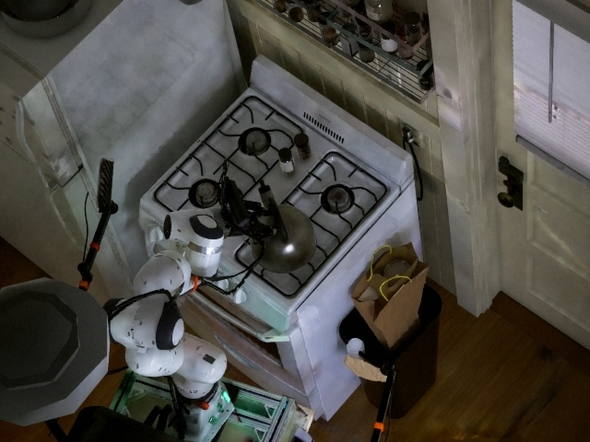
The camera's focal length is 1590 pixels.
Distance of the kettle located at (292, 249) from the lens? Measure in m. No need to be exact. Answer: ~4.5 metres
Is pixel (567, 99) in front of the paper bag located at (399, 319), as seen from the camera? Answer: yes
For this image, determine the depth of pixel (90, 181). Measure in m. No need to be exact. Answer: ~4.7 metres
quick check: pixel (389, 92) or pixel (21, 228) closer to cam? Answer: pixel (389, 92)
Please tell me the depth of pixel (205, 412) as seen from the camera. Measure in m. No need to be exact. Answer: ~4.5 metres
Tell me the distance from the viewpoint to pixel (268, 18). Measure in m. No need to be exact. Answer: ~4.7 metres
